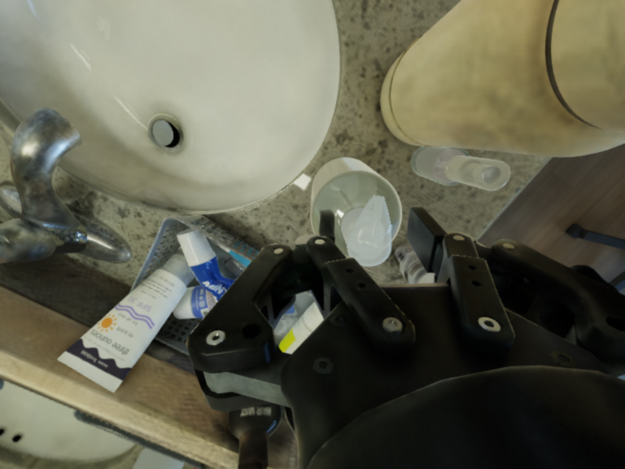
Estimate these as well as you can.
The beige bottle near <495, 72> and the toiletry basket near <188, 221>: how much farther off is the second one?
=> 181 mm.
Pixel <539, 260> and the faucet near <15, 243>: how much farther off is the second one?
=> 159 mm.
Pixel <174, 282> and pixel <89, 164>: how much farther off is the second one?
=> 50 mm.
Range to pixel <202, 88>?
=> 418 mm.
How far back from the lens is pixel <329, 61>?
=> 325 mm.
